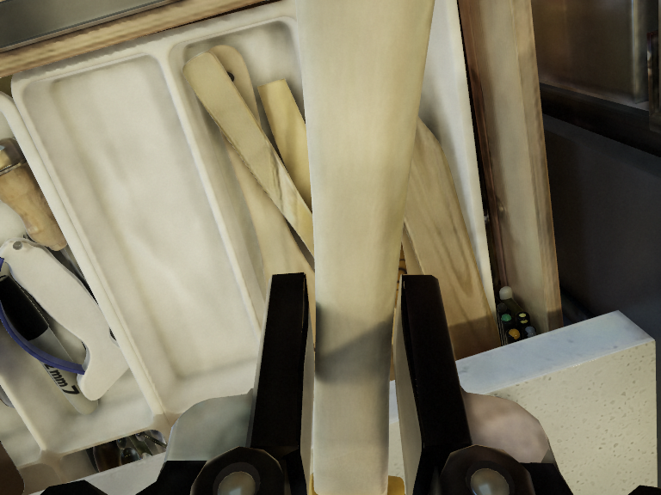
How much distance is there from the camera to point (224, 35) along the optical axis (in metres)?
0.39

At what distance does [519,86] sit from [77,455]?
1.505 ft

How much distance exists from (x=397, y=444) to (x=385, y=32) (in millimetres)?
331

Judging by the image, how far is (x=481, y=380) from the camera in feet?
1.20

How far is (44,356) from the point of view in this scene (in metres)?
0.43

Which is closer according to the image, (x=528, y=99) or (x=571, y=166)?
(x=528, y=99)

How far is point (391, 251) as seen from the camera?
0.290ft

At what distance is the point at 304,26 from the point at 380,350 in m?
0.06

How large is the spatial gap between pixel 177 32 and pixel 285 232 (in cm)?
15.6

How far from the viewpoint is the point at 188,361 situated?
491 mm

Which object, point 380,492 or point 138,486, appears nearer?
point 380,492

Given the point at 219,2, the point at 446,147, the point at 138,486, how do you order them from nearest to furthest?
the point at 219,2 → the point at 138,486 → the point at 446,147

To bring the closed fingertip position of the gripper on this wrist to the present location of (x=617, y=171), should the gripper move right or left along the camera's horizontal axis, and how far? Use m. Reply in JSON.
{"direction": "right", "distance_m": 0.169}

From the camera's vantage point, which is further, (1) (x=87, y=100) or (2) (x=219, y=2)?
(1) (x=87, y=100)

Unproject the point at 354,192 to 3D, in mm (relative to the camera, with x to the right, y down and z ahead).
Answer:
(3, -8, 82)

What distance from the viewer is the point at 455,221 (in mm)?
433

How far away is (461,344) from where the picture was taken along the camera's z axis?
18.00 inches

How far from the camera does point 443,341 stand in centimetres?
9.1

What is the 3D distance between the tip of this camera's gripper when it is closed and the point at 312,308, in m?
0.33

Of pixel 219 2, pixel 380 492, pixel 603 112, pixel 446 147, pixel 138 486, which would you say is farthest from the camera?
pixel 446 147

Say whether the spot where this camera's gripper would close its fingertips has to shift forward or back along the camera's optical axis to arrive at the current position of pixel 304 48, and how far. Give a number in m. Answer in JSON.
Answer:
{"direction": "back", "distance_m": 0.041}

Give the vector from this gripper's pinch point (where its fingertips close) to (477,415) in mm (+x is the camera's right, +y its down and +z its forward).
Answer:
(17, 13, -28)

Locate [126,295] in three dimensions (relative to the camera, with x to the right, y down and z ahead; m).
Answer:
(-0.155, 0.036, 0.431)

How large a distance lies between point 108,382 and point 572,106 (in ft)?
1.39

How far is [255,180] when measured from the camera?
0.42 m

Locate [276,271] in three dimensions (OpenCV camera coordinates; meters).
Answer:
(-0.041, 0.018, 0.433)

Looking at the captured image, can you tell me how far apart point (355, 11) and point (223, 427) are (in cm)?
5.9
